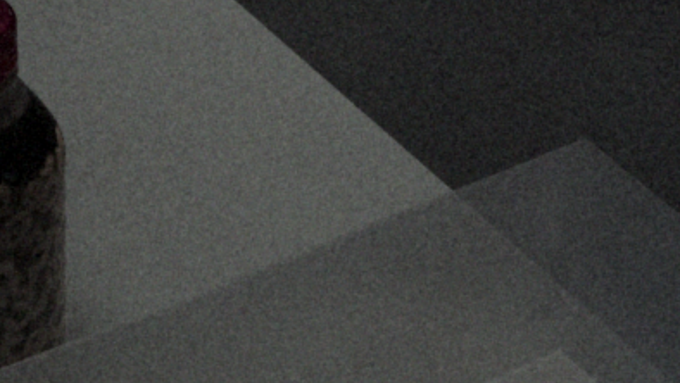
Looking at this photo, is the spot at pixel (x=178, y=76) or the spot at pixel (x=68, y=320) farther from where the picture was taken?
The spot at pixel (x=178, y=76)
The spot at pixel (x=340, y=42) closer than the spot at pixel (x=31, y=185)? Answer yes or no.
No
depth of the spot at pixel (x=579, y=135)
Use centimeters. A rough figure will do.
218 cm
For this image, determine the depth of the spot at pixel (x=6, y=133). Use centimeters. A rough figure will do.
62 cm
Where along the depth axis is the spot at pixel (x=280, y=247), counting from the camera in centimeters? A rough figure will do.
76 cm
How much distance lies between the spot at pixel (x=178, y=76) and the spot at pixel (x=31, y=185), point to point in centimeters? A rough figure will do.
22 cm
